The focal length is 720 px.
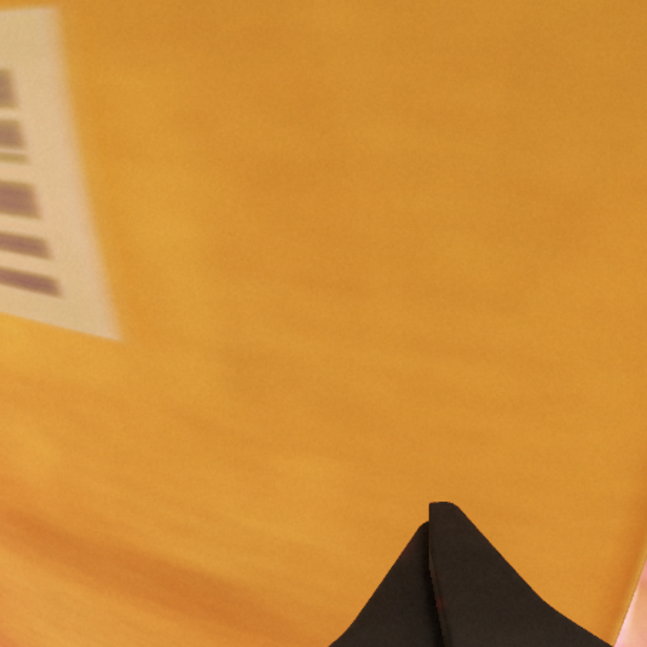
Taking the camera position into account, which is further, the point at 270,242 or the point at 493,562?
the point at 270,242

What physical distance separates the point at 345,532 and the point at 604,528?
4.4 centimetres

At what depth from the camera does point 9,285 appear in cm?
12.0

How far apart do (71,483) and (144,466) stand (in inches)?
1.05

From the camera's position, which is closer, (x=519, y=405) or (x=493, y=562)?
(x=493, y=562)

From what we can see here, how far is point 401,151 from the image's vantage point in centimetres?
7.9

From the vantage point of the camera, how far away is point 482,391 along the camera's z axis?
94mm

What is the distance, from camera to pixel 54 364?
4.97 inches

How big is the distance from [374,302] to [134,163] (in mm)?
37

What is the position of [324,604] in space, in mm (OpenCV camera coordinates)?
(-1, 56, 138)

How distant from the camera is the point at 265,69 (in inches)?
3.14

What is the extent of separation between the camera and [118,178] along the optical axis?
3.82 inches

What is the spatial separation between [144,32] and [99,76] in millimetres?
10

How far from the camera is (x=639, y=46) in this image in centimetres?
6.3

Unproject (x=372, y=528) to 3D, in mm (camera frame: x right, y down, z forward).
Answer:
(8, 34, 118)

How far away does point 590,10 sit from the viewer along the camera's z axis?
63 millimetres

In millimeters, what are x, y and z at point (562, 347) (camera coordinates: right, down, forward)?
(29, 3, 86)

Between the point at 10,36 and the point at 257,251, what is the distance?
0.047m

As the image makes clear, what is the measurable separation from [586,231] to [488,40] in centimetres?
2.4

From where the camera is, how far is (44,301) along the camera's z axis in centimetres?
11.8
